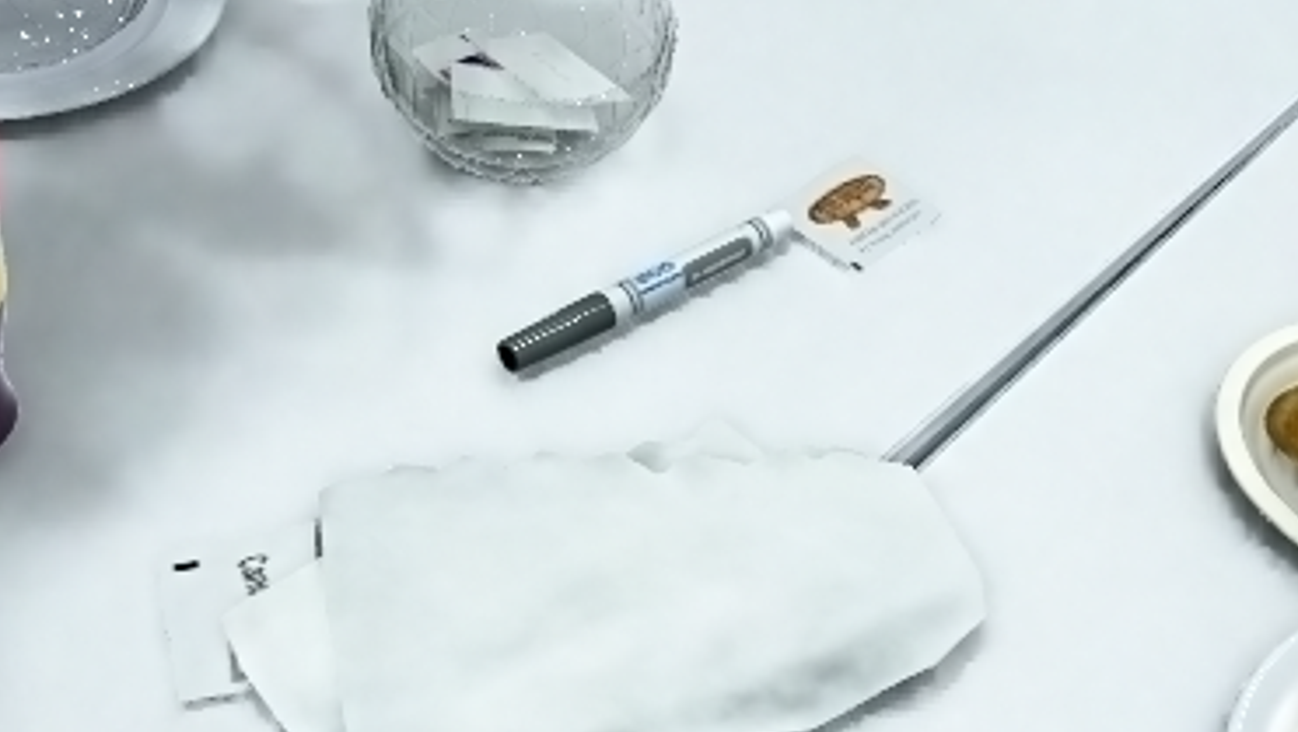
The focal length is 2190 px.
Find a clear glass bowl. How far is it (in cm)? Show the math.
Location: (558, 138)
Edges: (370, 57), (670, 57)
Apparent span = 670 - 370 = 300 px
Physical span ≈ 11.9 cm
Distance = focal length × physical span / apparent span = 2190 × 11.9 / 300 = 86.9 cm
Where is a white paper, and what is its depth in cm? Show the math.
Location: (551, 579)
Edges: (252, 685), (944, 512)
Apparent span = √((944 - 252)² + (685 - 512)²) = 713 px
Physical span ≈ 24.2 cm
Distance = focal length × physical span / apparent span = 2190 × 24.2 / 713 = 74.3 cm
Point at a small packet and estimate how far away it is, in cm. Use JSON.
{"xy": [855, 208], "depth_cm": 90.2}
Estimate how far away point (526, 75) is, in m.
0.902
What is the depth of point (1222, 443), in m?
0.806
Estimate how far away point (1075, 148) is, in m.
0.962
